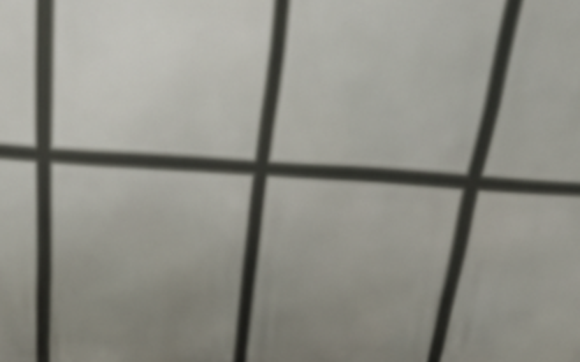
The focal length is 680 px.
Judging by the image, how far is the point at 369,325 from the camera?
0.14m

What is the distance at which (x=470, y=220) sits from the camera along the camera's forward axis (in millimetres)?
131

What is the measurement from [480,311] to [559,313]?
1.5 cm

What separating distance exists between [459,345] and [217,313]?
1.88 inches

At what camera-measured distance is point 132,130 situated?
0.11 metres

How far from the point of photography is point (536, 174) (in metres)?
0.13

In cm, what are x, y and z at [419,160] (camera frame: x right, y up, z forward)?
(2.2, 0.4, 12.6)

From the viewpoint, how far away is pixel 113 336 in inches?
5.07

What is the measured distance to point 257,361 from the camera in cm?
13.5

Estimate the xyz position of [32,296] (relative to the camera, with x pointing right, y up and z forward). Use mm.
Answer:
(-48, -22, 123)

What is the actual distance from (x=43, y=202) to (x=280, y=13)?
5.3 cm

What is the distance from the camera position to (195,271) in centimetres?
12.6

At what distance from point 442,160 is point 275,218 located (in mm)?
31

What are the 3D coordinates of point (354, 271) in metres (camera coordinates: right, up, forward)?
(0.012, -0.017, 0.131)

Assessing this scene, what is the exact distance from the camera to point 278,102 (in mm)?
117

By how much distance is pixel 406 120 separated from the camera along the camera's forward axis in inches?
4.81

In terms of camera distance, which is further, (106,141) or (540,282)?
(540,282)

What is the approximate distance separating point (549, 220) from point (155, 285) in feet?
0.24

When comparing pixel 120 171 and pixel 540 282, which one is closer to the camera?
pixel 120 171

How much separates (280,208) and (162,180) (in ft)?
0.07
